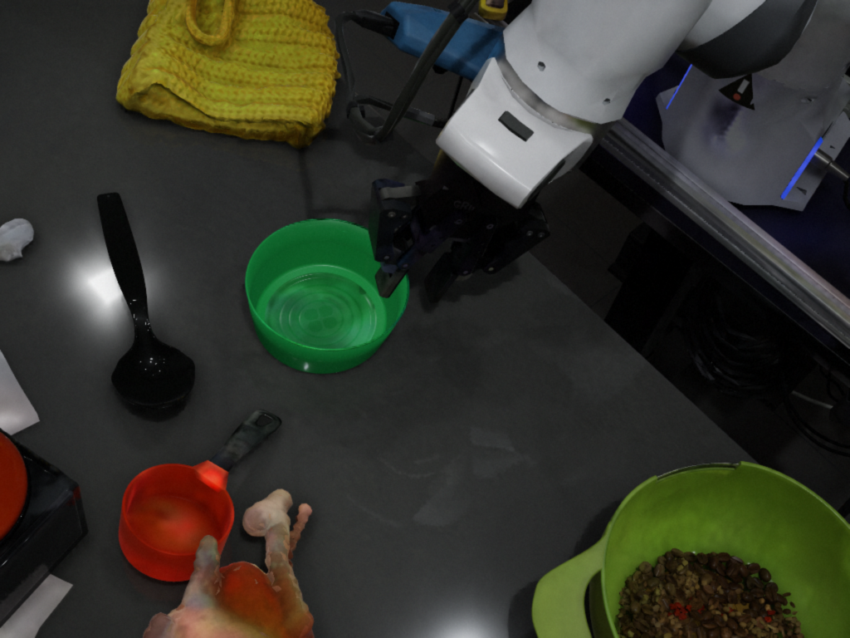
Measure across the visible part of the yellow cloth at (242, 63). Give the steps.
Actual size ≈ 17.4 cm
Opposite edges: (132, 44), (335, 79)
Size in pixels = √((335 − 132)² + (79 − 44)²) = 206 px
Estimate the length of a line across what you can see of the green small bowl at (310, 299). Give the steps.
Actual size ≈ 11.9 cm
Opposite edges: (269, 235), (374, 353)
Size in pixels = √((374 − 269)² + (353 − 235)²) = 158 px
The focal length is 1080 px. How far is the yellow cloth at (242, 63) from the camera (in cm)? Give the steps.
Depth = focal length × actual size ÷ size in pixels = 1080 × 17.4 ÷ 206 = 91.2 cm
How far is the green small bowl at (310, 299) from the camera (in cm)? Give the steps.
Depth = focal length × actual size ÷ size in pixels = 1080 × 11.9 ÷ 158 = 81.3 cm
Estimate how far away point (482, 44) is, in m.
0.710
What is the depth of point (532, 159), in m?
0.620
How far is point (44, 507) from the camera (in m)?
0.627
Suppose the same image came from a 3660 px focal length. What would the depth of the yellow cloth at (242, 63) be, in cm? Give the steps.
Depth = focal length × actual size ÷ size in pixels = 3660 × 17.4 ÷ 206 = 309.1 cm
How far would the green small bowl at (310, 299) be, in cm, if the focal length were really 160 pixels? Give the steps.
Depth = focal length × actual size ÷ size in pixels = 160 × 11.9 ÷ 158 = 12.1 cm
